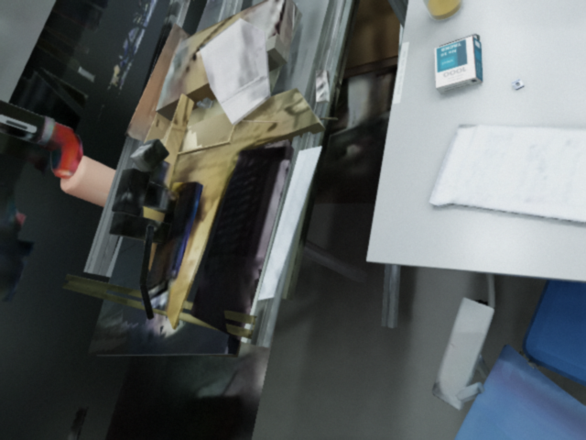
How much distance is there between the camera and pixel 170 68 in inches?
40.78

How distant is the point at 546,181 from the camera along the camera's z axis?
19.89 inches

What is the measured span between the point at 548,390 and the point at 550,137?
38.3cm

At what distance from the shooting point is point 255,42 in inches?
33.18

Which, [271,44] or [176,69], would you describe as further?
[176,69]

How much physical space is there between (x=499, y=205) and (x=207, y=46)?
2.616 ft

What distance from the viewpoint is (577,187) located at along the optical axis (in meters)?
0.483

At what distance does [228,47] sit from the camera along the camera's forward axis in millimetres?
902

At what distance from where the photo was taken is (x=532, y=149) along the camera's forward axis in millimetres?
528

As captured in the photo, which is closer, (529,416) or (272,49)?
(529,416)

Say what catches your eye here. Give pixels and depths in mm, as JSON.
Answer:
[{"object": "white rectangular slab", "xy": [487, 159], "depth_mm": 557}, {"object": "small teal white box", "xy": [451, 55], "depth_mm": 633}]

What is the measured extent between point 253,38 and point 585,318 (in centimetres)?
87.4

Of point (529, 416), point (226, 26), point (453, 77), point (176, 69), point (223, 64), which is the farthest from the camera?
point (176, 69)

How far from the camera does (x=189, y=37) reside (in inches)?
40.73

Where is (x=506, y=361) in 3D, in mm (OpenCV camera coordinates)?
(344, 228, 599)

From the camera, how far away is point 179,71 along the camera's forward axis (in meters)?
1.004

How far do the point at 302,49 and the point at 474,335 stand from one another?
2.328ft

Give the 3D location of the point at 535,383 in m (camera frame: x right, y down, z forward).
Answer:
(0.375, 0.253, 0.576)
